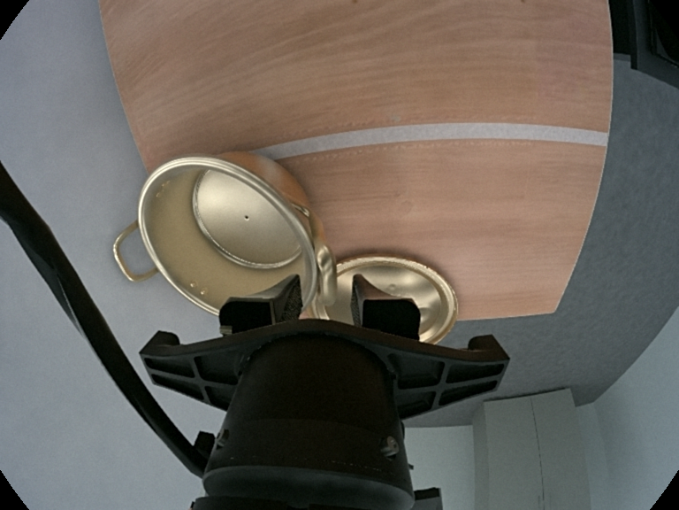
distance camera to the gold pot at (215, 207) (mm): 246
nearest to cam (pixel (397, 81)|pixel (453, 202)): pixel (397, 81)
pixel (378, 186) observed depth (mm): 216
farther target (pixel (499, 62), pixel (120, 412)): pixel (120, 412)
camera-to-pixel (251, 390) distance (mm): 66
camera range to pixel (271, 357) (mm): 78
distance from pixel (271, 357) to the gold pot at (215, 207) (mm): 210
